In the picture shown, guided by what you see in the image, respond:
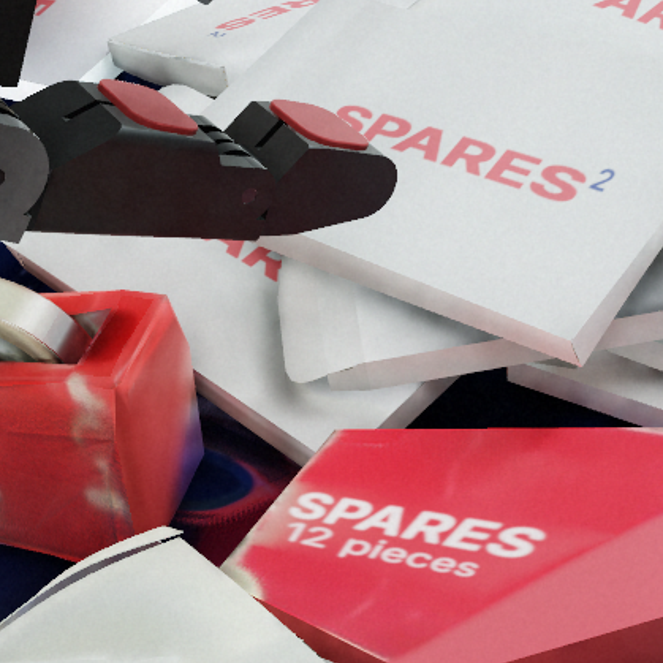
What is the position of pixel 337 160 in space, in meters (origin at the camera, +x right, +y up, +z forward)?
(0.002, 0.059, 0.545)

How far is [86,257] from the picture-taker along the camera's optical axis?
708mm

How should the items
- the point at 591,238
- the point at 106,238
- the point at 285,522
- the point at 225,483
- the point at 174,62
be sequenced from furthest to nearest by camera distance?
1. the point at 174,62
2. the point at 106,238
3. the point at 225,483
4. the point at 591,238
5. the point at 285,522

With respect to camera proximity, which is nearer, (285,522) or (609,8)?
(285,522)

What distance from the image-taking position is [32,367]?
1.976 ft

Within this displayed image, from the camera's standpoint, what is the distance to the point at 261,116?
55.2cm

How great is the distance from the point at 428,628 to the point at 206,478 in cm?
18.4

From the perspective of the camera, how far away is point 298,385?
64.6 cm

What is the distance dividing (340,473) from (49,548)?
0.133 meters

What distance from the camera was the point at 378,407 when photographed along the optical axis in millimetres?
636

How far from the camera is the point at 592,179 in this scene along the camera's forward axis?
62.5cm

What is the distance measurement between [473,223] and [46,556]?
220mm

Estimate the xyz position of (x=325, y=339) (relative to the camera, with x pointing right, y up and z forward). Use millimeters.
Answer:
(-3, -3, 644)

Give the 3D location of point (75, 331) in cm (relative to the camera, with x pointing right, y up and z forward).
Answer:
(-10.2, 0.0, 62.3)

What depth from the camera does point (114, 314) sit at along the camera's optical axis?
0.620m

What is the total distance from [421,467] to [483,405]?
11.8 centimetres

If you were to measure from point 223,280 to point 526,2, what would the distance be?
0.211 meters

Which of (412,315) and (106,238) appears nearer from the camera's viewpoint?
(412,315)

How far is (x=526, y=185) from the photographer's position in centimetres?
63.6

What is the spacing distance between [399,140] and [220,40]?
0.199m

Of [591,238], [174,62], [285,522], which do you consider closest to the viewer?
[285,522]

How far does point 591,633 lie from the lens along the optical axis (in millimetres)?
510
